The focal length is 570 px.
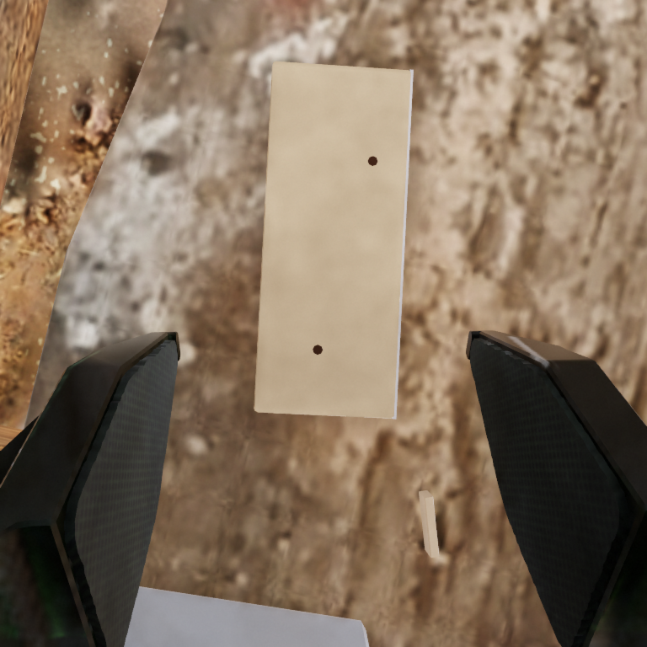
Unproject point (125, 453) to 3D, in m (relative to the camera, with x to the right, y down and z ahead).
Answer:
(-0.025, 0.016, 0.072)

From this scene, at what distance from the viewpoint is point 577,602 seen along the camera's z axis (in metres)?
0.067

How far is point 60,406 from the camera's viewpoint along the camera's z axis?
0.067 metres

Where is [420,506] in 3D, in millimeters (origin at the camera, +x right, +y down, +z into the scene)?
(21, 40, 126)

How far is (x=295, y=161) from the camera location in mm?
113

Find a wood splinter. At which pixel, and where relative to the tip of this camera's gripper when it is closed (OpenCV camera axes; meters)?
(428, 531), offset (0.021, 0.040, 0.013)

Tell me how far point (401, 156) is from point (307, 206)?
0.070ft

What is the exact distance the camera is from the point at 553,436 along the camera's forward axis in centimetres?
7.2

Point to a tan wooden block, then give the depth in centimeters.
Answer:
[306,344], 11.3 centimeters

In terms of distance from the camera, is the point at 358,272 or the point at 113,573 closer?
the point at 113,573

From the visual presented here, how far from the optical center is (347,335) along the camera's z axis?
0.370 feet

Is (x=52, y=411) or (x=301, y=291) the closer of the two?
(x=52, y=411)

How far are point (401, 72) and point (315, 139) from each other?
0.022 meters

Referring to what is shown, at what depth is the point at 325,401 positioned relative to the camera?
0.113 m

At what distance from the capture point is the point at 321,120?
0.372 feet

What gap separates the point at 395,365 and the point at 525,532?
0.134ft

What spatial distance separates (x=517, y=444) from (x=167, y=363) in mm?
57

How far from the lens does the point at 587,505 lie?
6.4 centimetres

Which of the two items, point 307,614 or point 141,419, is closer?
point 141,419
